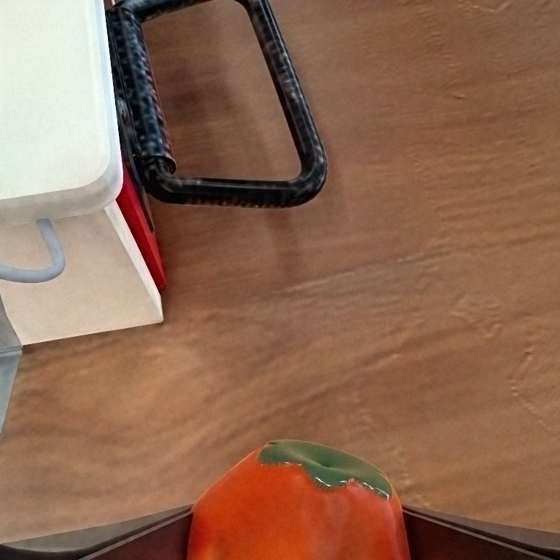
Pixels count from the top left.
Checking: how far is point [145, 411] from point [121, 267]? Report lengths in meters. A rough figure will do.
0.06m

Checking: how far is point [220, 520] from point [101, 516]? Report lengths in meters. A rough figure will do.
0.10m

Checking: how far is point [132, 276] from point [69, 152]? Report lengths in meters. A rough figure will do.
0.06m

